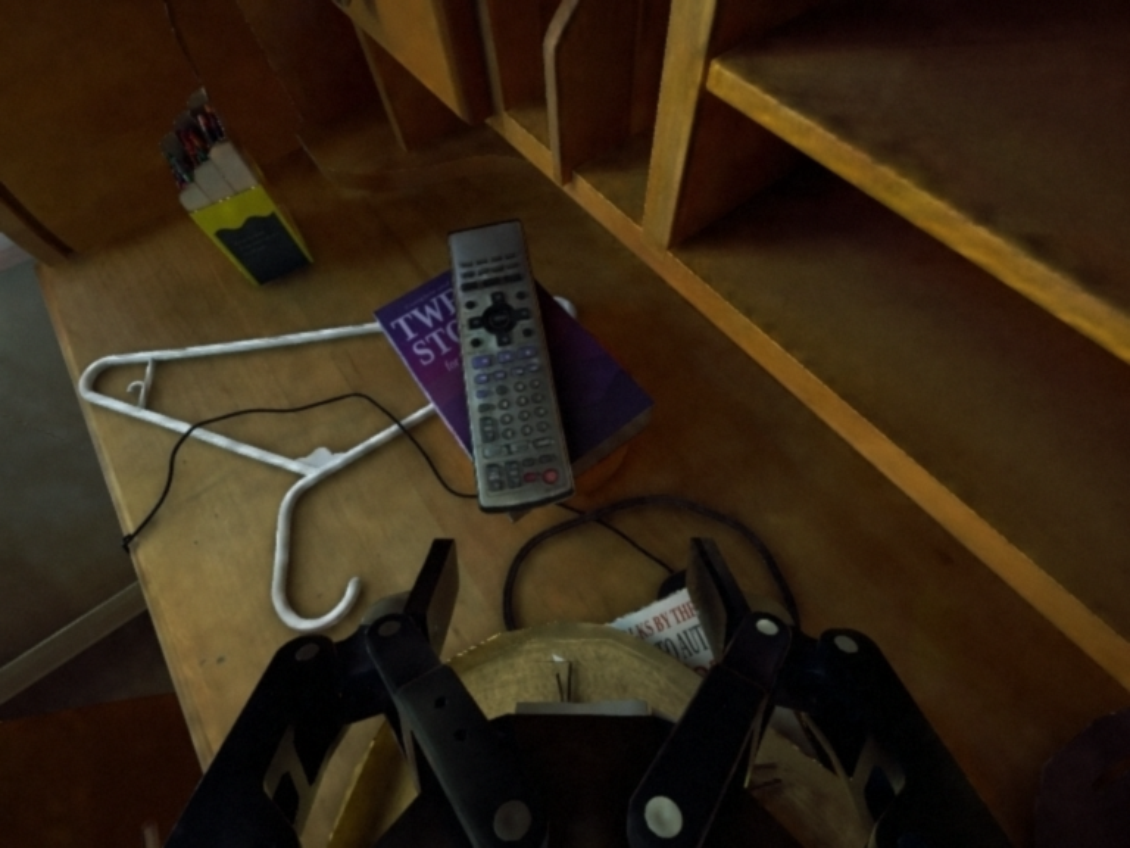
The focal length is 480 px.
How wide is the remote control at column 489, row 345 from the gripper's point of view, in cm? 5.1 centimetres
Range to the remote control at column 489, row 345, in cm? 28.6 centimetres
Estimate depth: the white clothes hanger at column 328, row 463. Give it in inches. 14.0 inches
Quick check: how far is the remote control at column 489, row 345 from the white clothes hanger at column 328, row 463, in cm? 16.6 centimetres
